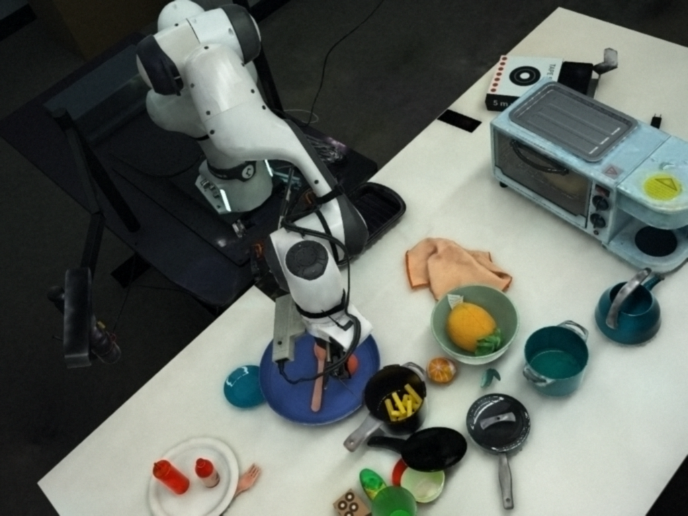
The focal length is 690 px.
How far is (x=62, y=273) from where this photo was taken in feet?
9.195

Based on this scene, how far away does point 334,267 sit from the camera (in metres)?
1.091

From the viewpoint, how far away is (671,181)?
1.281m

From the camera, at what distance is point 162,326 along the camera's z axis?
254.1 centimetres

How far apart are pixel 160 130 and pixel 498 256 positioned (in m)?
1.106

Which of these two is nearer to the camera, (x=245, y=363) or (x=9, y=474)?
(x=245, y=363)

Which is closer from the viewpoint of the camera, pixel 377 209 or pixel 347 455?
pixel 347 455

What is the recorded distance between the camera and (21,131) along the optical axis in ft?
7.205

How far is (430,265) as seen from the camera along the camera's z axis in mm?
1490

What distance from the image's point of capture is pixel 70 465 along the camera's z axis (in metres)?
1.391

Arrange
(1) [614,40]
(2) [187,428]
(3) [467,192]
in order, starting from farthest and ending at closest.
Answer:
1. (1) [614,40]
2. (3) [467,192]
3. (2) [187,428]

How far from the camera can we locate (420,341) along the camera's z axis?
55.65 inches

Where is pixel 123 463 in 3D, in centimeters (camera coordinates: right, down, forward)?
(-44.0, 41.2, 137.0)

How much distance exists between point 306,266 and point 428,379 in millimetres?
430

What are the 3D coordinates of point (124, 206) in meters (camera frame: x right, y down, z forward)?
(-0.562, -0.132, 1.756)

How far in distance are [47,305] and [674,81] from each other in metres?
2.323

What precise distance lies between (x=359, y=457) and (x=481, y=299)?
0.395 m
